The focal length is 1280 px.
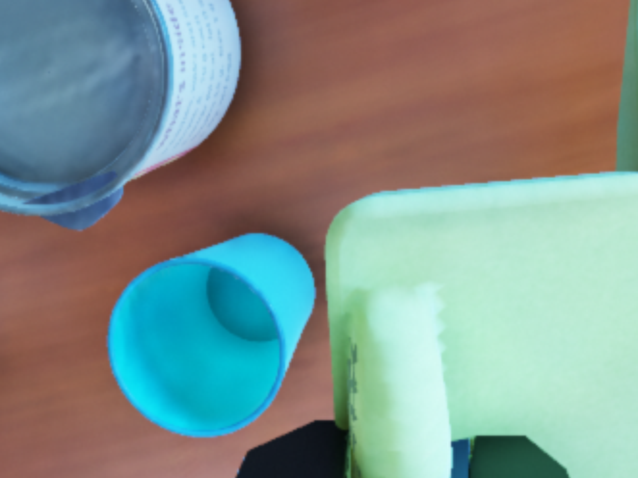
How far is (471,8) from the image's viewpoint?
31.3cm

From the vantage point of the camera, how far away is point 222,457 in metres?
0.354

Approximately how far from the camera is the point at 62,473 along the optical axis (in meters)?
0.366

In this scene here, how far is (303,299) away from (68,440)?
0.089 m

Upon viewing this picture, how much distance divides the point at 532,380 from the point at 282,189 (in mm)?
200

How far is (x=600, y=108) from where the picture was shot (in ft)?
1.020

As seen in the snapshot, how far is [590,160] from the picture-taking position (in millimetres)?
314

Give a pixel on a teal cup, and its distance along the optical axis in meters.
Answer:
(216, 347), 0.332 meters

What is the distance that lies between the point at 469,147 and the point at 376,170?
0.081 ft

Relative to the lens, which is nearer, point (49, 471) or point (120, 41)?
point (120, 41)

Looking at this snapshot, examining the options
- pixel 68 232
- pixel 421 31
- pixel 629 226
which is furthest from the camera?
pixel 68 232

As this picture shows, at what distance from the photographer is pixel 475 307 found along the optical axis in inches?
5.19

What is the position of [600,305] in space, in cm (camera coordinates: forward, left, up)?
(13.4, -3.0, -0.7)

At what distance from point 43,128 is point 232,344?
3.14 inches

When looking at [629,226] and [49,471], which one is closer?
[629,226]

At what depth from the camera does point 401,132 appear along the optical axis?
12.74 inches

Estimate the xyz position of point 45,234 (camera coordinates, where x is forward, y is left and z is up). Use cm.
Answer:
(35.2, 7.3, 0.2)

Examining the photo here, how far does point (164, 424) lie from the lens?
0.296m
